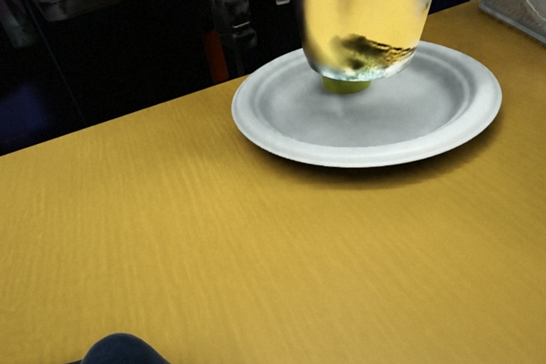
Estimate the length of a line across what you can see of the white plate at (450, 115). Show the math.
True size: about 16.4 cm
Opposite edges: (232, 114), (501, 97)
Size in the image = sqrt((501 - 232)^2 + (114 - 97)^2) = 270 px
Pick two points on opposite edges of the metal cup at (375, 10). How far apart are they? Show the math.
True size: about 6.4 cm
Opposite edges: (296, 18), (429, 6)
Size in the image = sqrt((429 - 296)^2 + (18 - 6)^2) = 134 px
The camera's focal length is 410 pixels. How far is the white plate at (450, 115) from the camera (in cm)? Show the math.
Distance from the camera = focal length * true size / size in the image = 410 * 16.4 / 270 = 24.9 cm
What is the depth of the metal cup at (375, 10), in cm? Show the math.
Distance from the camera = focal length * true size / size in the image = 410 * 6.4 / 134 = 19.6 cm
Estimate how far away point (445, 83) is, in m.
0.286
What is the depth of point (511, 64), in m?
0.302
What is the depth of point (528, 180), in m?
0.206
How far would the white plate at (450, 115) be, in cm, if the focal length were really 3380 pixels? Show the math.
Distance from the camera = focal length * true size / size in the image = 3380 * 16.4 / 270 = 205.3 cm
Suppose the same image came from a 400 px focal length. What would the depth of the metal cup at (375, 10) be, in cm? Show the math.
Distance from the camera = focal length * true size / size in the image = 400 * 6.4 / 134 = 19.1 cm
